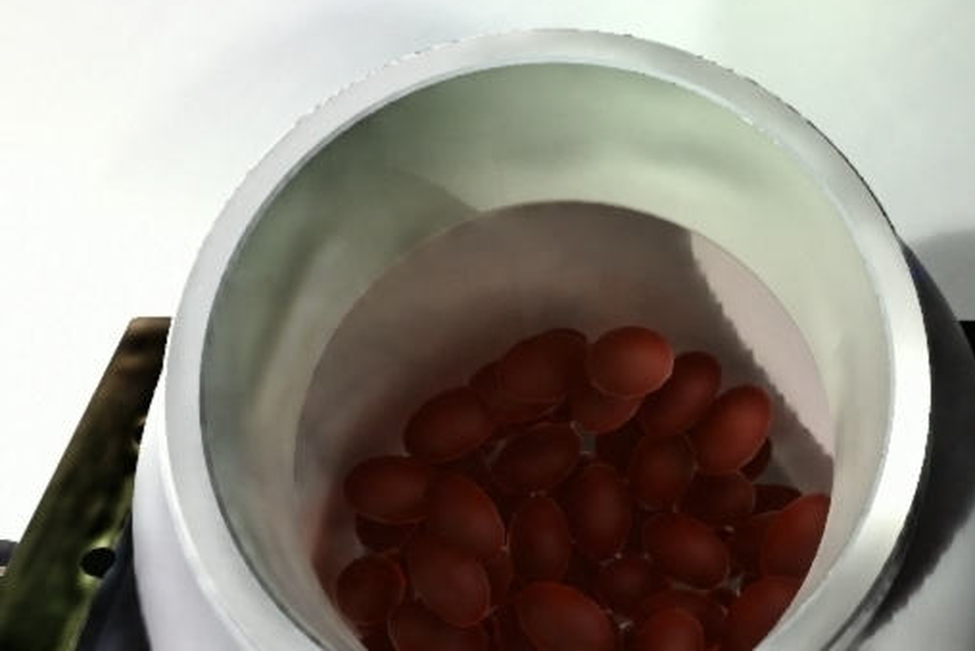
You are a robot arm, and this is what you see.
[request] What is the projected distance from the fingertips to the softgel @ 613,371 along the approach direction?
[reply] Measured along the approach axis, the fingertips are short of the softgel @ 613,371 by 0.4 inches.
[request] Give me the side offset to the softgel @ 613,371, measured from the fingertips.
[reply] The left/right gap between the gripper fingers and the softgel @ 613,371 measures 0.1 inches to the right.
